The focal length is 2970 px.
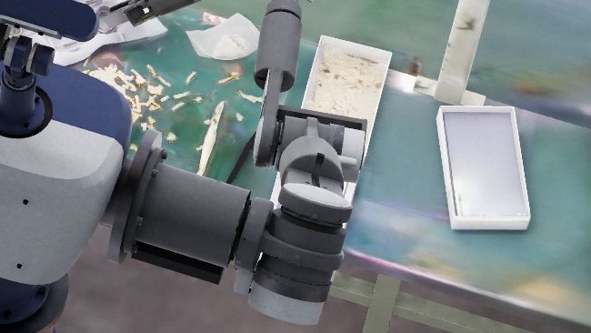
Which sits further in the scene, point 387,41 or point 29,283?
point 387,41

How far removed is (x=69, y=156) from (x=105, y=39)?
0.863 meters

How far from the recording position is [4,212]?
370.0cm

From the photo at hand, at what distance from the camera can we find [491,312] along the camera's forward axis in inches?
205.64

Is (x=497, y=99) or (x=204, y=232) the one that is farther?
(x=497, y=99)

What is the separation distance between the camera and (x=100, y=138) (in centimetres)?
367.7

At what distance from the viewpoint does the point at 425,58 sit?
15.056ft

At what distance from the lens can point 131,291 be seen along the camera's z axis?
5.149 meters

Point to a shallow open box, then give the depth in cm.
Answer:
[480,176], 444.3 cm

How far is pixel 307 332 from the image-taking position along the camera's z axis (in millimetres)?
5148

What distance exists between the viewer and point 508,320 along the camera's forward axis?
521.8cm

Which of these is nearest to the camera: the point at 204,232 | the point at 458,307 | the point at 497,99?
the point at 204,232

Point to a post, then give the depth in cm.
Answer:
(455, 93), 451.8 cm

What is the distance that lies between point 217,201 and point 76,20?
0.307m

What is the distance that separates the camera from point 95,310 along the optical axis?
16.787 feet

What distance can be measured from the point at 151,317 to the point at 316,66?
2.511 ft

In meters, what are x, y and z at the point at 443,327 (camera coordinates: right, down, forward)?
(0.249, 0.272, 5.002)

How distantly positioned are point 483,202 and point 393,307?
2.009 ft

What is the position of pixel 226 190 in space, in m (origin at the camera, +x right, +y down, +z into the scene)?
(-0.086, 0.030, 3.729)
